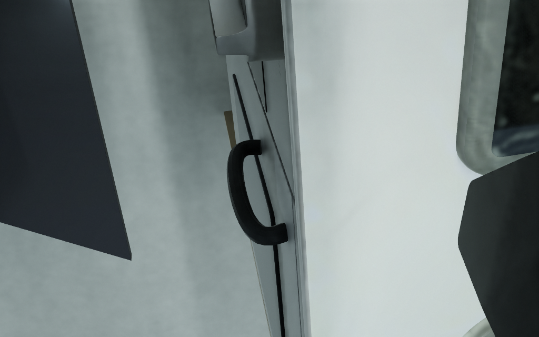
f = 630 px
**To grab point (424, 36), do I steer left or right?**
Measured against the claw, point (424, 36) lies right.

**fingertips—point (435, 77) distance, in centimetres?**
From the end effector fingertips to point (435, 77) it is 8.9 cm.

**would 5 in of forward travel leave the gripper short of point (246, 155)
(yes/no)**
yes

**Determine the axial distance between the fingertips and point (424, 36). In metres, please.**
The forward distance from the fingertips along the gripper's pointing direction to point (424, 36) is 0.072 m.

